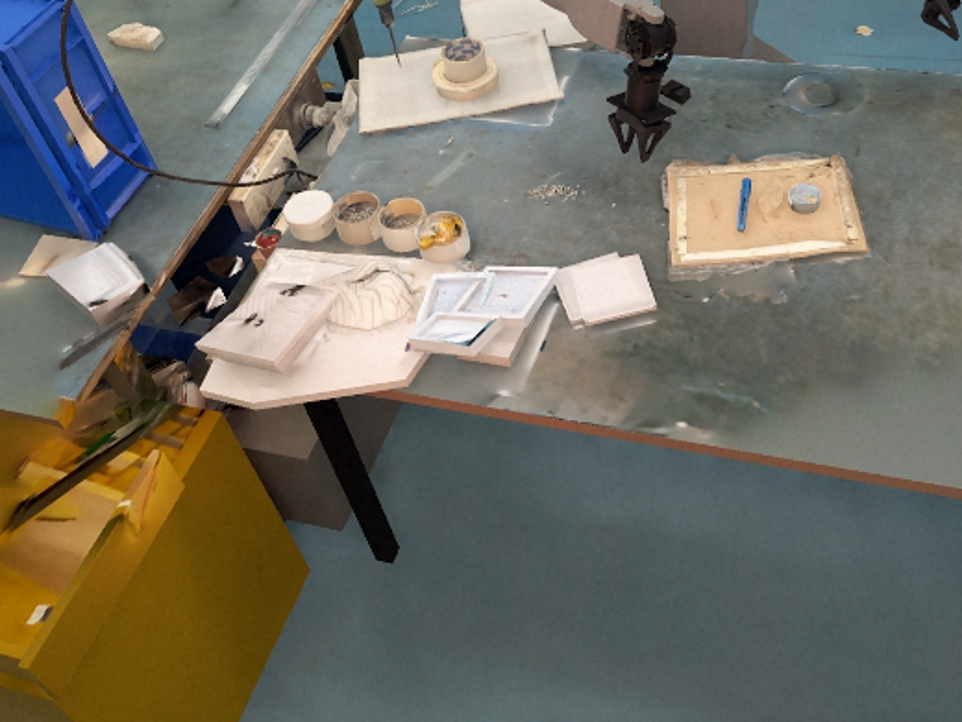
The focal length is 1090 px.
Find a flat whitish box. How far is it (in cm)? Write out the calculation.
Location: (300, 308)
Endpoints: (234, 362), (325, 287)
Span in pixels = √((325 − 234)² + (362 − 287)²) = 118 px
Physical span ≈ 18.5 cm
Depth = focal length × physical span / span in pixels = 1090 × 18.5 / 118 = 170.9 cm
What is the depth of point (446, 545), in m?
2.40
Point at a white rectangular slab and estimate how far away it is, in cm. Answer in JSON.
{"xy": [415, 104], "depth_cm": 217.6}
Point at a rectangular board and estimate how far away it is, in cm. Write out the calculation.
Location: (781, 228)
Endpoints: (669, 222), (854, 199)
Span in pixels = √((854 − 669)² + (222 − 199)²) = 186 px
Physical span ≈ 31.3 cm
Depth = focal length × physical span / span in pixels = 1090 × 31.3 / 186 = 183.4 cm
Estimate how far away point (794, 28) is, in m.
3.56
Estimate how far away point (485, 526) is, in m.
2.42
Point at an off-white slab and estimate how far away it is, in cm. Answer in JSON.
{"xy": [359, 354], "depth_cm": 174.0}
